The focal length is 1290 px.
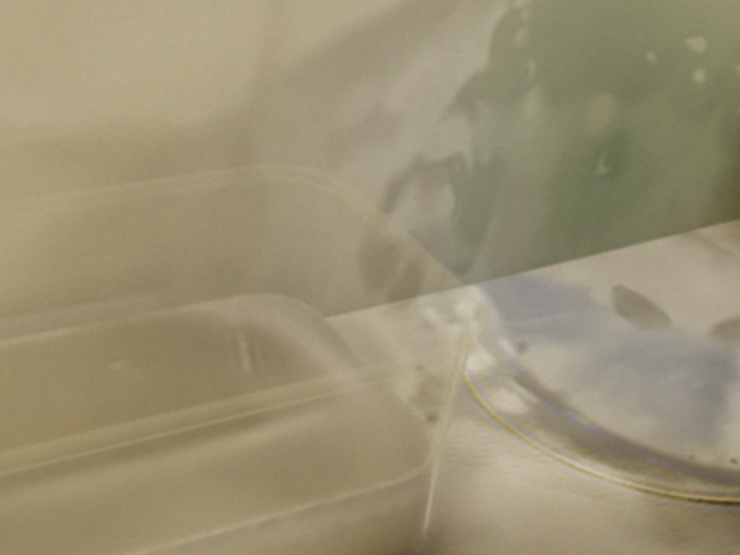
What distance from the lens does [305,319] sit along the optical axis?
34.3 cm

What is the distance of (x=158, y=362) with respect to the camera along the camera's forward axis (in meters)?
0.319

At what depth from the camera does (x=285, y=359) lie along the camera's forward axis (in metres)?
0.325

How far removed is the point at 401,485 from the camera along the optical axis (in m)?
0.287

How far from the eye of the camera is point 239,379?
316mm

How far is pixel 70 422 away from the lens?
0.294m

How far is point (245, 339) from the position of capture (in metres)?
0.332

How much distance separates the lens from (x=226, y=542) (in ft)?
0.880

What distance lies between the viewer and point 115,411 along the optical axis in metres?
0.300

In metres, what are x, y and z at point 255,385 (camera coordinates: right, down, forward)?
(-0.028, 0.027, 0.314)
